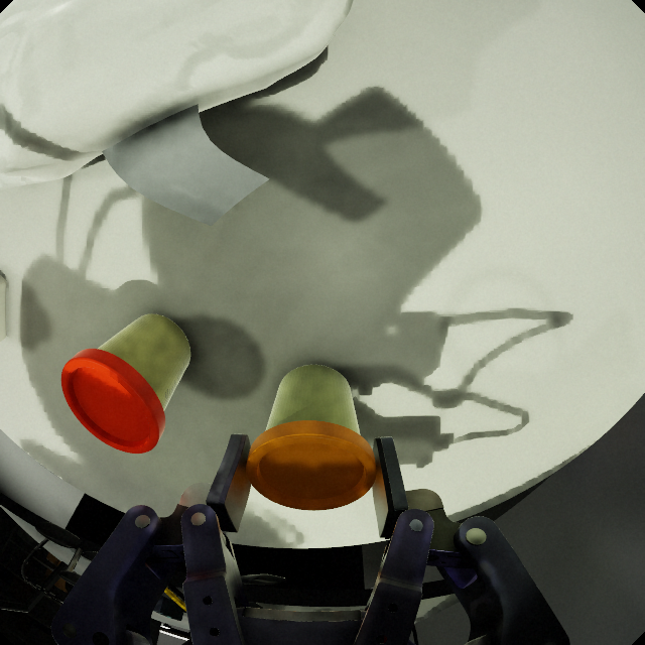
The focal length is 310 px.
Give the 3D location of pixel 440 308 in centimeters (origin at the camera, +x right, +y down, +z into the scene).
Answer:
(5.6, -0.6, 13.9)

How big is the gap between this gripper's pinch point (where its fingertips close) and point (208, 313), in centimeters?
7.8

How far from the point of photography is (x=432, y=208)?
11.9 centimetres

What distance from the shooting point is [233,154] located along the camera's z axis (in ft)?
0.362

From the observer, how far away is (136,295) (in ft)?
0.452

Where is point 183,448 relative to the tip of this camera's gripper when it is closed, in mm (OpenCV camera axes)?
(-92, 35, 60)

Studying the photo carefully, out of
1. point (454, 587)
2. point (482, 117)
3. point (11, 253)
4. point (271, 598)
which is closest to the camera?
point (454, 587)

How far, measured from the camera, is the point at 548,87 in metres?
0.087

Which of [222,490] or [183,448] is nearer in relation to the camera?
[222,490]

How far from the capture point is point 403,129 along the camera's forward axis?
105mm

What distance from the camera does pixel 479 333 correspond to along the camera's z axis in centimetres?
14.4

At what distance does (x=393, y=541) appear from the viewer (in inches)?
2.83

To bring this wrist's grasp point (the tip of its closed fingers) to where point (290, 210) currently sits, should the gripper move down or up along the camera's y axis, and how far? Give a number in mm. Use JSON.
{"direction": "up", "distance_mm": 99}

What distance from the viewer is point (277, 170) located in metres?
0.114

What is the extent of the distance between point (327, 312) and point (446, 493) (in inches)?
7.25

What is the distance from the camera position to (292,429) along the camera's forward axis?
0.328ft

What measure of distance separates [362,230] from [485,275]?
0.063m

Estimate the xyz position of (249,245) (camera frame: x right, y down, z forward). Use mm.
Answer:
(-31, -33, 127)

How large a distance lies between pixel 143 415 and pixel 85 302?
0.088 metres

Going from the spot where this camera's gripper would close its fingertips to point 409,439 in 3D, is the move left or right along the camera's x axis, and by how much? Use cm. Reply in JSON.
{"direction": "right", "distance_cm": 5.9}

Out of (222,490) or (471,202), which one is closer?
(222,490)

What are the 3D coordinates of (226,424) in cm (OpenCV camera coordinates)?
(-5.8, 6.2, 17.3)

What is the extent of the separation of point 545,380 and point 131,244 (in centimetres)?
24.9

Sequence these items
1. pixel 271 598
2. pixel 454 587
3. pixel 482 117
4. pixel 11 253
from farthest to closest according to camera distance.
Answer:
pixel 271 598 > pixel 11 253 > pixel 482 117 > pixel 454 587

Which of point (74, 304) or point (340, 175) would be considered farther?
point (74, 304)

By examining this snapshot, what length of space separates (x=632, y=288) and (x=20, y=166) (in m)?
0.296

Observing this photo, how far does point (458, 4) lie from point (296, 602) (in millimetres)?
456
